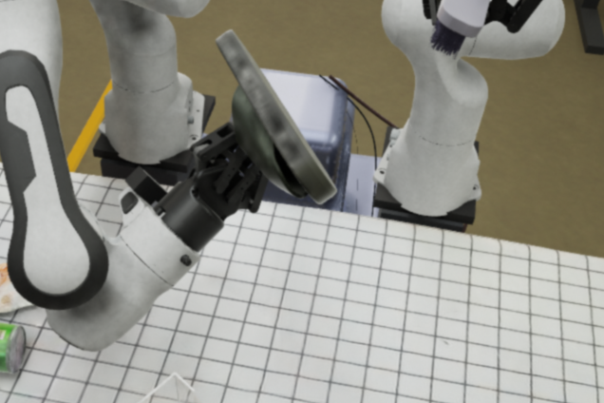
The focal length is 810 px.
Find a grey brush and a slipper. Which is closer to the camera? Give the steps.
Grey brush: at (459, 3), depth ≈ 64.3 cm
Slipper: at (258, 135), depth ≈ 82.5 cm
Compare the depths: 64.3 < 82.5
Answer: grey brush
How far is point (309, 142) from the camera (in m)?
1.460
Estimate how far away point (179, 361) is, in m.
1.153
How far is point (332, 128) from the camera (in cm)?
146.8
